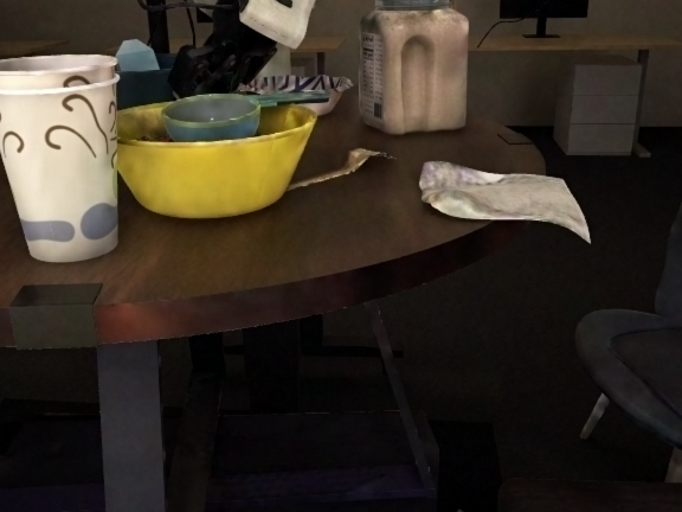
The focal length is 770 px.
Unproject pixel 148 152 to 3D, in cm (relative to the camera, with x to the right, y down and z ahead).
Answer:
(-13.5, -7.3, 53.7)

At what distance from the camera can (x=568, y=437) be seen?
218.3 cm

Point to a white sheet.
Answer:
(455, 185)

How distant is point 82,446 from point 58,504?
0.14 metres

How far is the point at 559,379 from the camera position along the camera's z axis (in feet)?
8.15

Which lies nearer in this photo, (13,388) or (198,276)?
(198,276)

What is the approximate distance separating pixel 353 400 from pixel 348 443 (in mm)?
1326

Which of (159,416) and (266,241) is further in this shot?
(159,416)

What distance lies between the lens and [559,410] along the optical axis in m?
2.31

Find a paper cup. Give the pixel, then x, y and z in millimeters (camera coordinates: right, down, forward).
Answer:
(39,139), at (-184, -71, 465)

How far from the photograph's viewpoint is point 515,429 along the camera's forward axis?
7.288 ft

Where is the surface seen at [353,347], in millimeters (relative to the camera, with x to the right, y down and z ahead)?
(39, 289, 2429)

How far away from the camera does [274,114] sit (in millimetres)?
674

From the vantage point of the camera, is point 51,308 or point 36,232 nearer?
point 51,308

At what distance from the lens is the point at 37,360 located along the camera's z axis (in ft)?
8.56

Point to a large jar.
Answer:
(398,39)

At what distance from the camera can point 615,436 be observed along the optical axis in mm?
2189

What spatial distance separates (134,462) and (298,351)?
3.349 ft

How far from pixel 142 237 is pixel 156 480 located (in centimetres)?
22.6

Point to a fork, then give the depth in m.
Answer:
(348, 166), 0.713 m

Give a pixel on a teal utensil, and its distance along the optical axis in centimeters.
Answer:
[200, 112], 67.3 centimeters

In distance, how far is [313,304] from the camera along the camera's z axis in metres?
0.48
